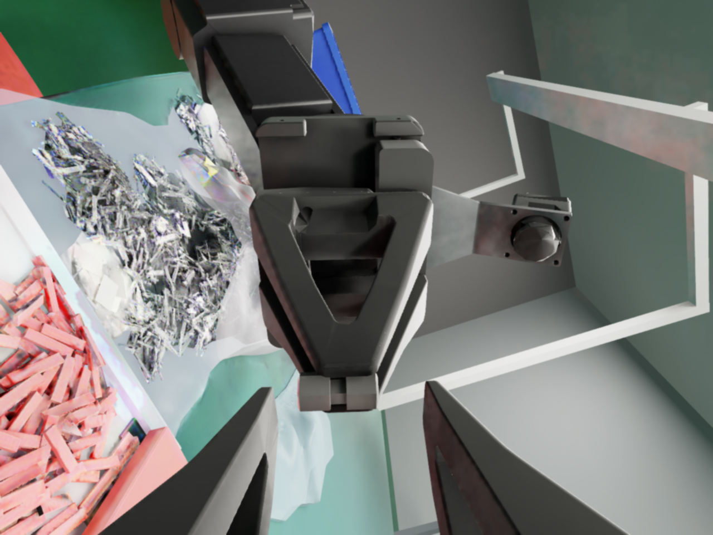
1. If I'm looking through this camera, how far away is the point at (74, 522)? Use cm. Answer in a sentence.
Seen from the camera, the point at (74, 522) lies at a depth of 24.8 cm.
2. Which has the larger distance to the camera, the point at (242, 364) or the point at (263, 423)? Answer in a sentence.
Depth comparison of the point at (242, 364) and the point at (263, 423): the farther is the point at (242, 364).
3. Checking: how far is the point at (312, 231) from the point at (235, 130)? Use cm. Answer in a sentence.
As the crow flies, the point at (312, 231) to the point at (235, 130) is 20.3 cm.
4. Give the 3D distance separating the point at (74, 522) and the point at (96, 434). Use cm. Answer in a sentence.
Taking depth into account, the point at (74, 522) and the point at (96, 434) are 4.9 cm apart.
